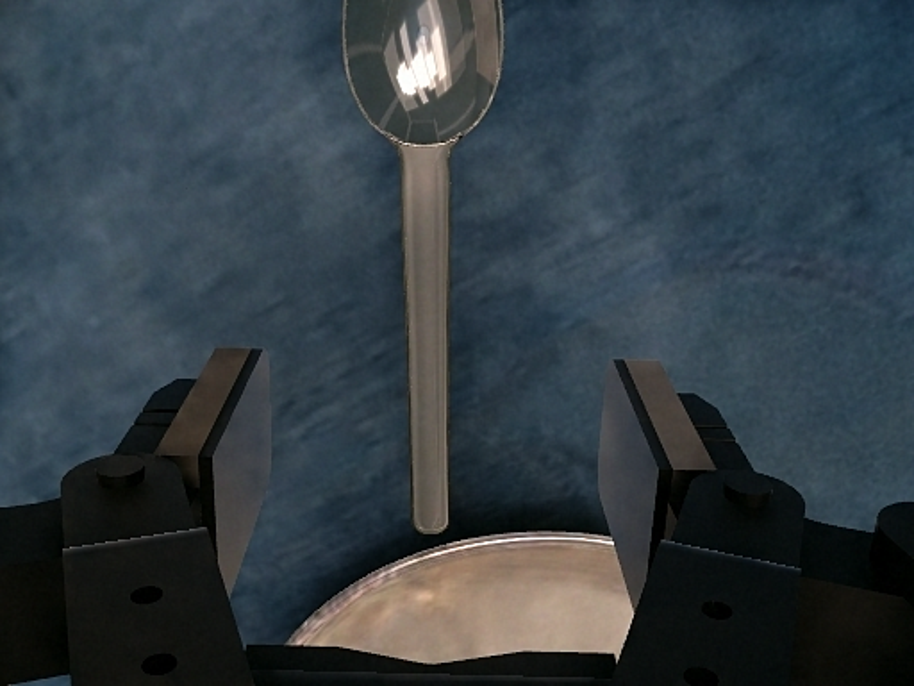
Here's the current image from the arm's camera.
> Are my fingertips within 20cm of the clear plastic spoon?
yes
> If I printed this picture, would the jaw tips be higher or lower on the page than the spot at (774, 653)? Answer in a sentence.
The jaw tips are higher in the picture.
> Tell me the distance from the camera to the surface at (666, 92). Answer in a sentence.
In this image, the depth of the surface at (666, 92) is roughly 21cm.
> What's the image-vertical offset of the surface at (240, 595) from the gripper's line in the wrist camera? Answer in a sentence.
In the eye-in-hand camera, the up/down gap between the gripper's aim and the surface at (240, 595) is 8cm down.
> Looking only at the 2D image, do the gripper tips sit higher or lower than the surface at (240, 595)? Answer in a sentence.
In the 2D image, the gripper tips appear higher than the surface at (240, 595).
